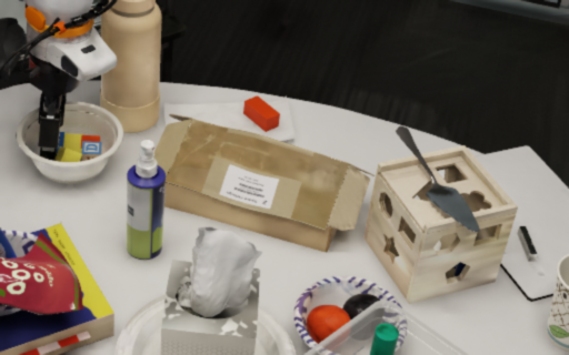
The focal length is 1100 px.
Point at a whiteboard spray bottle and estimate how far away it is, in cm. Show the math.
Location: (139, 208)
Edges: (126, 212), (164, 212)
Size in the image = 164 - 126 = 38 px
Real size ≈ 5.0 cm
Distance from the camera = focal length · real size / size in the image = 1100 · 5.0 / 38 = 144.7 cm
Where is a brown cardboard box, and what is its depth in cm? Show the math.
Location: (265, 186)
Edges: (245, 229), (271, 138)
Size in the image = √((271 - 245)² + (229 - 138)²) = 95 px
Real size ≈ 14.1 cm
Distance from the camera = focal length · real size / size in the image = 1100 · 14.1 / 95 = 163.3 cm
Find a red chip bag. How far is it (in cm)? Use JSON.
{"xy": [42, 293], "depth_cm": 130.7}
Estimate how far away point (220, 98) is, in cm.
184.2
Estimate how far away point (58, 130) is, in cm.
154.4
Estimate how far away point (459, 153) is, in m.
1.563
